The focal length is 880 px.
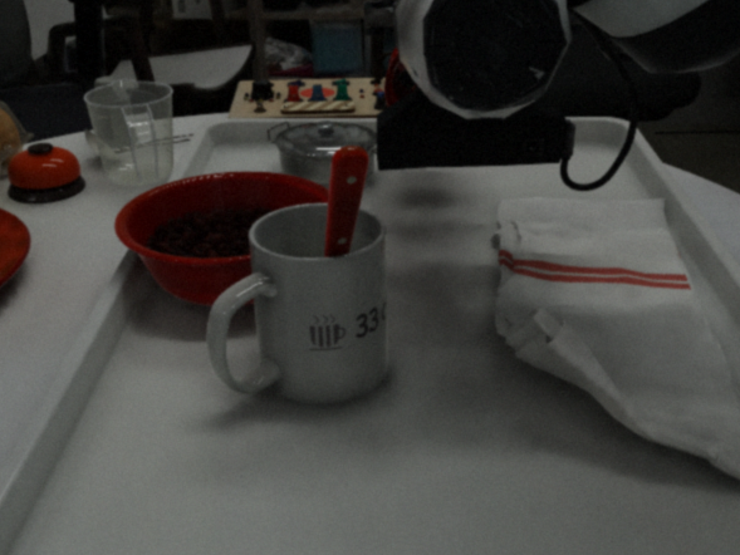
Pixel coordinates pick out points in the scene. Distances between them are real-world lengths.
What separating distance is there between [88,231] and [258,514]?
0.399m

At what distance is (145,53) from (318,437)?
1.826 meters

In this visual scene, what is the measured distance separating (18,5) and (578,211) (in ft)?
5.434

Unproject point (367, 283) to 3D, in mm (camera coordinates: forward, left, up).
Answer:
(501, 1, -3)

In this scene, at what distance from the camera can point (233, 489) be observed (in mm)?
461

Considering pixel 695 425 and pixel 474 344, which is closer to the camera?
pixel 695 425

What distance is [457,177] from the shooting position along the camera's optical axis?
84.9cm

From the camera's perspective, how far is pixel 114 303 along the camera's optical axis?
59.5 cm

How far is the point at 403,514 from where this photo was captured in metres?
0.443

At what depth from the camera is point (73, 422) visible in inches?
19.75

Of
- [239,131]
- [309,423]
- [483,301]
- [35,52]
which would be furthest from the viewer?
[35,52]

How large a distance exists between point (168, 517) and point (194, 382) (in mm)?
121

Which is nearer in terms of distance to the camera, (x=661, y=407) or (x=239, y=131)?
(x=661, y=407)

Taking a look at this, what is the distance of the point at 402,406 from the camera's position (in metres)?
0.524

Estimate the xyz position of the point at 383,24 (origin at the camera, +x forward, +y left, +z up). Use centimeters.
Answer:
(67.0, -1.0, 19.3)

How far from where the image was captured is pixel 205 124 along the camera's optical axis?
0.916 metres

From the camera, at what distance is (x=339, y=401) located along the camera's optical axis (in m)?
0.526
